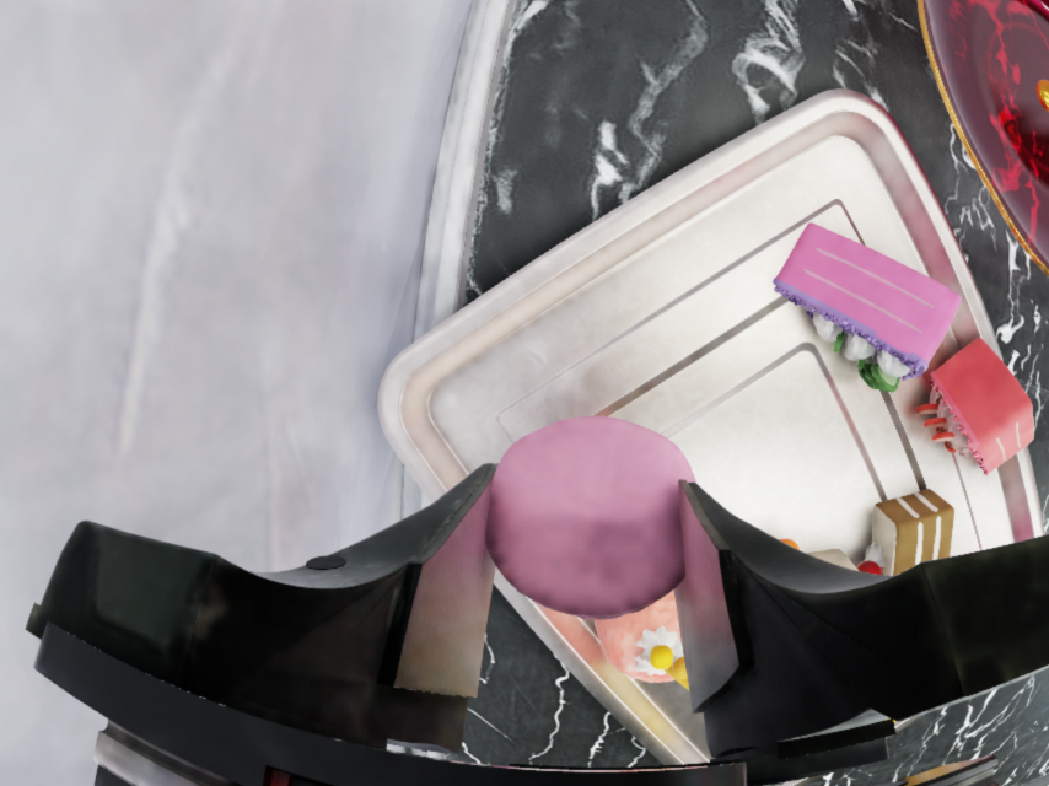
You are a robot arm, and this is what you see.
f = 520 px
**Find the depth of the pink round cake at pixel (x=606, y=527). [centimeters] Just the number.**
12.4

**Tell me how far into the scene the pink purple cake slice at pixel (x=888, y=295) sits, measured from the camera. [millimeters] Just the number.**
173

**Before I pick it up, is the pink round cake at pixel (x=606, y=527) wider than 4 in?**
no

